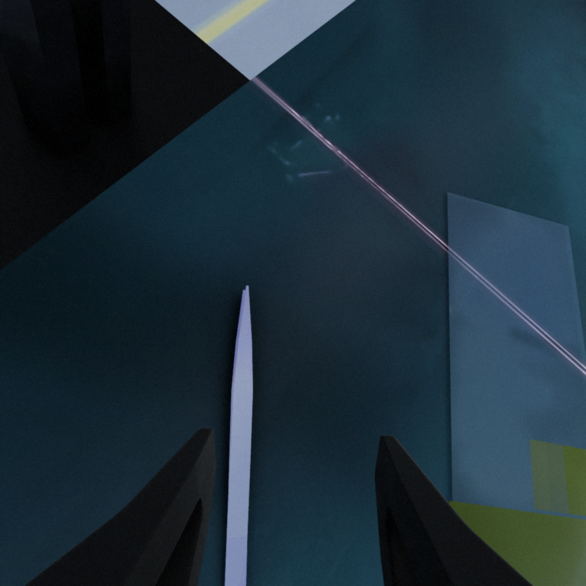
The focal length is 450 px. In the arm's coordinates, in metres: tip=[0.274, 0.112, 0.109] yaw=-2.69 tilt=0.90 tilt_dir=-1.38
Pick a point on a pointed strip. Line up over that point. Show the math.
Pointed strip: pixel (236, 571)
Where the gripper would land: (227, 454)
Offset right in the picture ~ 0.007 m
Offset up in the picture ~ -0.041 m
Picture right, in the arm's axes = (cos(yaw), sin(yaw)) = (cos(-2.69), sin(-2.69)) = (-0.900, -0.436)
Picture up, in the arm's axes = (-sin(yaw), cos(yaw)) = (0.436, -0.900)
Move = offset right * picture right + offset up * picture up = 0.007 * (-0.900, -0.436) + (-0.041) * (0.436, -0.900) = (-0.024, 0.034) m
Goal = tip + move = (0.274, 0.112) + (-0.024, 0.034) = (0.250, 0.146) m
Length of the move = sqrt((-0.024)**2 + 0.034**2) = 0.042 m
Lined up before the move (within 0.02 m)? 0.042 >= 0.02, so no
